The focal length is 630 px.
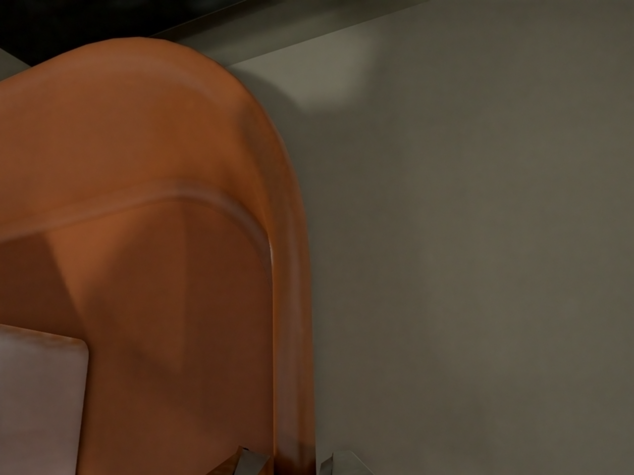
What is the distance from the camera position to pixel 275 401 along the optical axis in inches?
3.43

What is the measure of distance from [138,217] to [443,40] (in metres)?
0.082

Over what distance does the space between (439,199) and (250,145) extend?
0.043m

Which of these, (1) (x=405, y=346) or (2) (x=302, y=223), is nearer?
(2) (x=302, y=223)

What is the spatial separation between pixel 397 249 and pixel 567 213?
3.3 cm

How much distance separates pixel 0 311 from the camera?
168 mm

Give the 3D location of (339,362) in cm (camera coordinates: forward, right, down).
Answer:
(12.5, 0.4, 2.5)

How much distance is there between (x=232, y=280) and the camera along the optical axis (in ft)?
0.439

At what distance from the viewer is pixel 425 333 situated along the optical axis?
11.9 cm

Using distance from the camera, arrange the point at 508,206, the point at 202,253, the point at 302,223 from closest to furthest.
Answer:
the point at 302,223
the point at 508,206
the point at 202,253

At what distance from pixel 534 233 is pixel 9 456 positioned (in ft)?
0.364

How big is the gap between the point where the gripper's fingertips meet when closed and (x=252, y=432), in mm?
33

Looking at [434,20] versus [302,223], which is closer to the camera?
[302,223]

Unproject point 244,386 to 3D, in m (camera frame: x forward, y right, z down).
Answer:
(0.125, -0.014, 0.030)

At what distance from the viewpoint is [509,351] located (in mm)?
111

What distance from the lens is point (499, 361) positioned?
0.365 ft

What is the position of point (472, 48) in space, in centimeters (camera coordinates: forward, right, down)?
(13.2, 3.3, -4.0)

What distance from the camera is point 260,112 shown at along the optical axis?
4.01 inches

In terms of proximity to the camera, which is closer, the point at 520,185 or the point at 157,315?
the point at 520,185

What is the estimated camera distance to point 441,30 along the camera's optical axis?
5.37 inches

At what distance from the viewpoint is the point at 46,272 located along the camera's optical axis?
6.46 inches

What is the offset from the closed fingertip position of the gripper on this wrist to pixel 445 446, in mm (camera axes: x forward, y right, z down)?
(22, 27, 7)

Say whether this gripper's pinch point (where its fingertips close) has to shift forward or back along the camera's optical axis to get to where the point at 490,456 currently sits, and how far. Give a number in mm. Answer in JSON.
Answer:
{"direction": "forward", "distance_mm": 18}

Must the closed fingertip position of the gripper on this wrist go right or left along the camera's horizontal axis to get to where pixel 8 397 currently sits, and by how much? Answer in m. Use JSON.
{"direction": "left", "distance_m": 0.059}

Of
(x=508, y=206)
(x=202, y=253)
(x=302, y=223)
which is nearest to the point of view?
(x=302, y=223)

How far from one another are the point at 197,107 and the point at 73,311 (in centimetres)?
6.8
